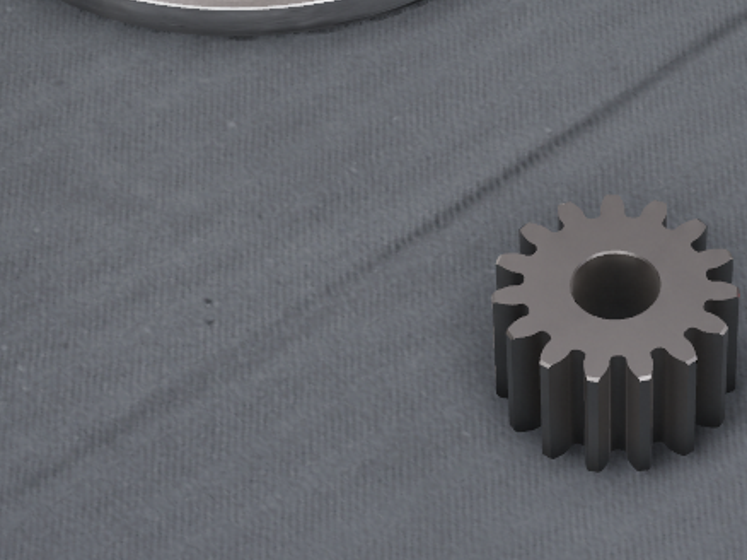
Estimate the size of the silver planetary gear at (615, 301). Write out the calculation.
Actual size ~ 4.5 cm
Opposite edges: (611, 194), (621, 450)
Apparent size = sqrt((621 - 611)**2 + (450 - 194)**2) = 256 px
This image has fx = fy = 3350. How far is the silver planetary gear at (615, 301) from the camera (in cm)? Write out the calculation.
Depth = focal length * actual size / apparent size = 3350 * 4.5 / 256 = 58.9 cm
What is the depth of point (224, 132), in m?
0.630
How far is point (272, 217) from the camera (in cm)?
61.7
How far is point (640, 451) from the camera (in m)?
0.574
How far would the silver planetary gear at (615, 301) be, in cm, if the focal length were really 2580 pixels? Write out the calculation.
Depth = focal length * actual size / apparent size = 2580 * 4.5 / 256 = 45.4 cm
